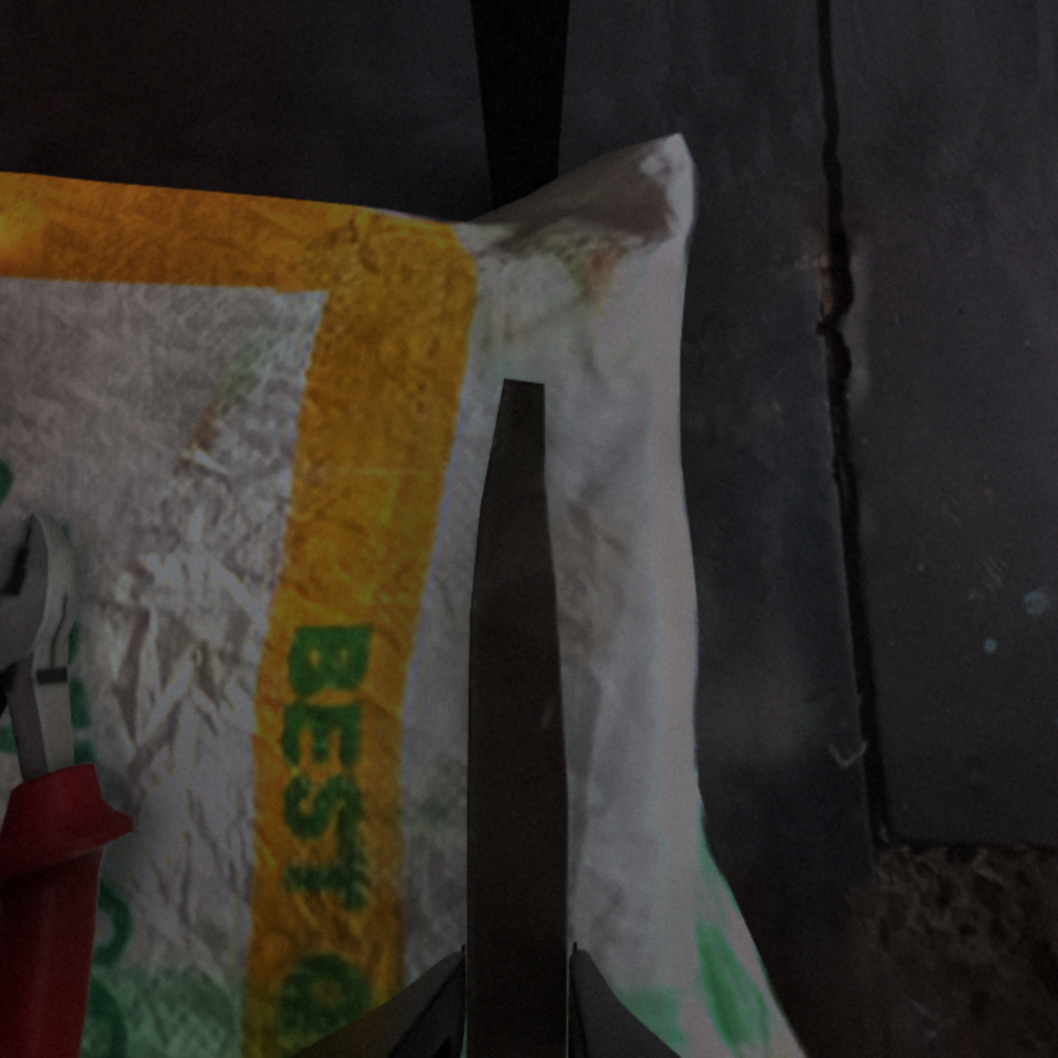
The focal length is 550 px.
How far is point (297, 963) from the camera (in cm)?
15.2
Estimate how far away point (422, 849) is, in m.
0.153
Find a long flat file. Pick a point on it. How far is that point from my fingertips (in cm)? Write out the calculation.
Where the fingertips would meet: pixel (518, 977), depth ≈ 13.7 cm
Long flat file: pixel (519, 942), depth ≈ 13.0 cm
Forward = object depth − fingertip depth = 13.0 − 13.7 = -0.7 cm
Right of the fingertips ≈ 0.1 cm
Down from the fingertips ≈ -1.4 cm
Total distance = √(forward² + right² + down²) = √((-0.7)² + 0.1² + (-1.4)²) = 1.6 cm
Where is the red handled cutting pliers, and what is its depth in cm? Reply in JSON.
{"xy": [16, 618], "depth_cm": 14.8}
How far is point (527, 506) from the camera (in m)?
0.138
